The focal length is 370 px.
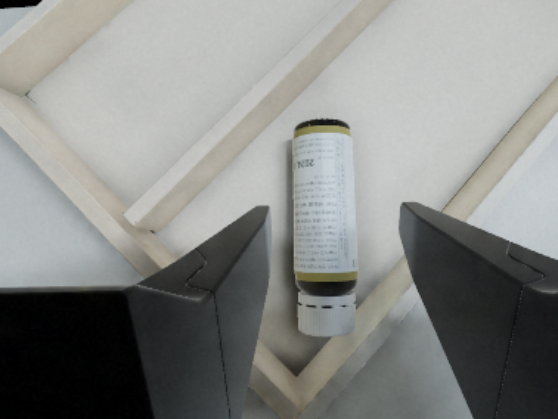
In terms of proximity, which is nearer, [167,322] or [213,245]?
[167,322]

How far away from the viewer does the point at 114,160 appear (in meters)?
0.161

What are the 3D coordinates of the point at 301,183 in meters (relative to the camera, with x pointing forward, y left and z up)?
(0.138, -0.009, 0.011)

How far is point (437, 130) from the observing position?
0.522 ft

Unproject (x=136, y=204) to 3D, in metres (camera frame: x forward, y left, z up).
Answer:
(0.133, 0.050, 0.003)

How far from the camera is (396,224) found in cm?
15.7

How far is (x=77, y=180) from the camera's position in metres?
0.134

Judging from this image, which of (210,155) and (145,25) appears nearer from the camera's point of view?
(210,155)

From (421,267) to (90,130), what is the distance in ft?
0.479

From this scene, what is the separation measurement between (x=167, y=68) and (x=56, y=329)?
149 mm

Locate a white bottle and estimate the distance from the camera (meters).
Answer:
(328, 152), 0.134 meters

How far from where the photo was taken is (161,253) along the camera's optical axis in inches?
5.74

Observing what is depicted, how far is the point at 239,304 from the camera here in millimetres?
75

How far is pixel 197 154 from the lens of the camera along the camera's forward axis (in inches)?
5.27

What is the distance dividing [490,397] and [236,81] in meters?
0.142

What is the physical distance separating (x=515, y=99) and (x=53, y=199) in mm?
210

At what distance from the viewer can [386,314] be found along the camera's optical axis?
12.8cm
